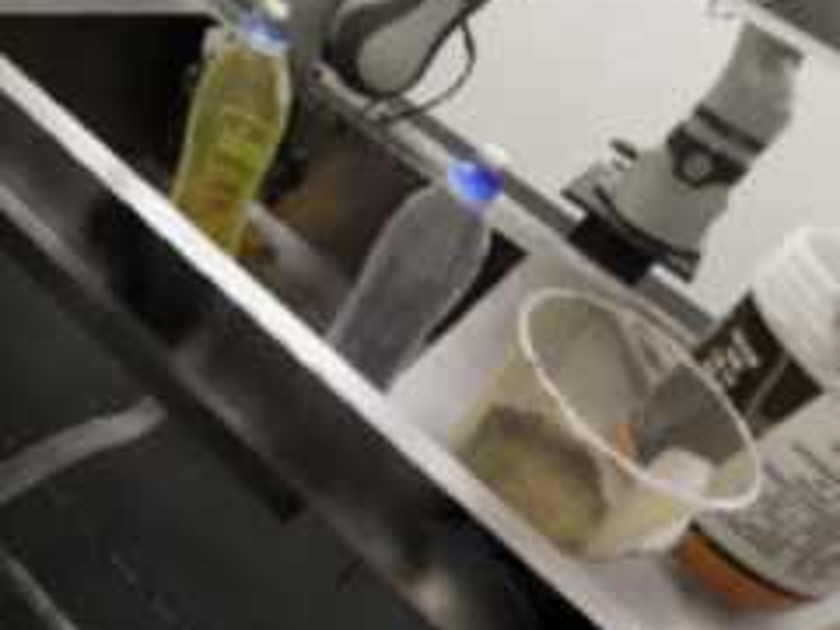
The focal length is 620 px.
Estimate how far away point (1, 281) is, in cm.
151.1
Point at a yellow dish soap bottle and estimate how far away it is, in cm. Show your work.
Location: (236, 89)
Edges: (193, 105), (279, 139)
Span in pixels = √((279 − 193)² + (139 − 105)²) = 92 px
True span ≈ 5.7 cm
Distance from the camera = focal length × true span ÷ span in pixels = 620 × 5.7 ÷ 92 = 38.4 cm
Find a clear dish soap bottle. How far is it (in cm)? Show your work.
Location: (369, 341)
Edges: (385, 230), (464, 289)
Span in pixels = √((464 − 385)² + (289 − 230)²) = 99 px
True span ≈ 5.6 cm
Distance from the camera = focal length × true span ÷ span in pixels = 620 × 5.6 ÷ 99 = 35.1 cm
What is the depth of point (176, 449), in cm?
137.8
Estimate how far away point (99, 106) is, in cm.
87.2
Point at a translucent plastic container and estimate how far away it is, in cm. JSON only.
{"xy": [572, 439], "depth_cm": 29.1}
